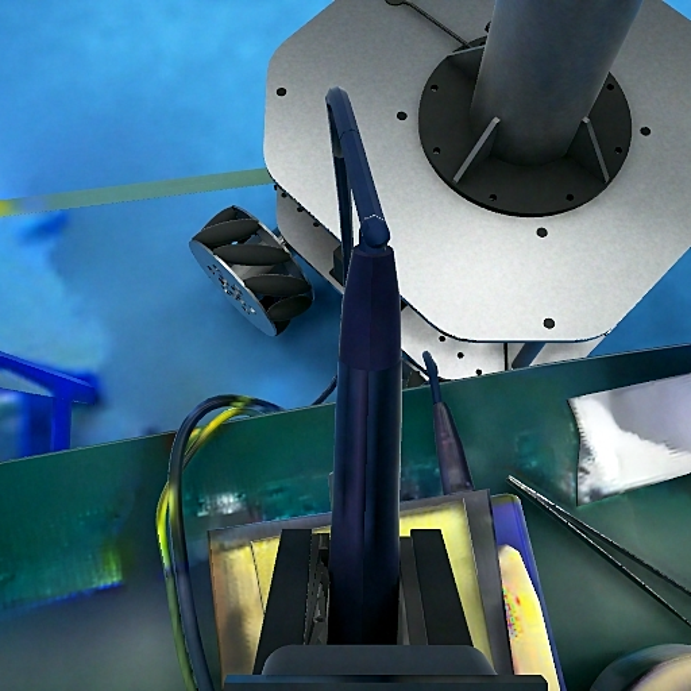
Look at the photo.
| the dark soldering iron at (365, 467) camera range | 13.4 centimeters |
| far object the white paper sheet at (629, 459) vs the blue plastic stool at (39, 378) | The blue plastic stool |
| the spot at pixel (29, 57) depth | 133.8 centimeters |
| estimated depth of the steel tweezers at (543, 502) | 35.8 centimeters |
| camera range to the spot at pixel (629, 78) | 93.5 centimeters |
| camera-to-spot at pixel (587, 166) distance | 87.8 centimeters |
